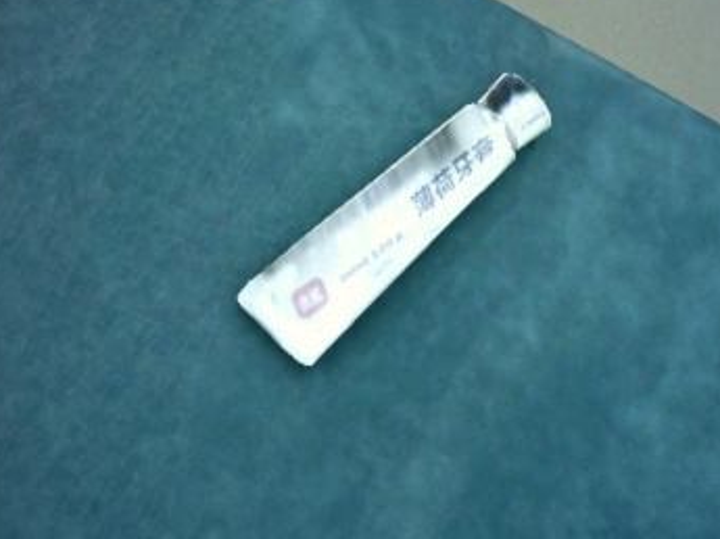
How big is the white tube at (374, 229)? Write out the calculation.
Real size ≈ 15.4 cm
Opposite edges: (270, 334), (491, 112)
Apparent size = √((491 − 270)² + (334 − 112)²) = 313 px
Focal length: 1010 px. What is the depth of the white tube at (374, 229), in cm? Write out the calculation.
Distance from the camera = focal length × real size ÷ apparent size = 1010 × 15.4 ÷ 313 = 49.7 cm
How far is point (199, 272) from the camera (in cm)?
50.9
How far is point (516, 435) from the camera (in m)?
0.503
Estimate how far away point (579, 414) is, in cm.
50.8
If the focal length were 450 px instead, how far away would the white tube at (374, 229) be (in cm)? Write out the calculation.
Distance from the camera = focal length × real size ÷ apparent size = 450 × 15.4 ÷ 313 = 22.1 cm
